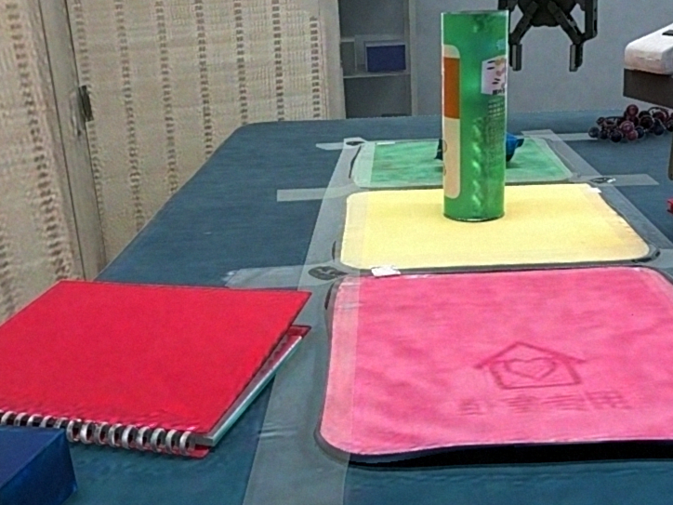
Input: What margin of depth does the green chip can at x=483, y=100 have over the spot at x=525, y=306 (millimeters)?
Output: 172 mm
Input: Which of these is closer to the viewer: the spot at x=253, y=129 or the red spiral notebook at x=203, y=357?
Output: the red spiral notebook at x=203, y=357
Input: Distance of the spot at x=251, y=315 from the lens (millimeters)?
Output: 594 mm
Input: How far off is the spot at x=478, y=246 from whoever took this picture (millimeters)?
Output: 780 mm
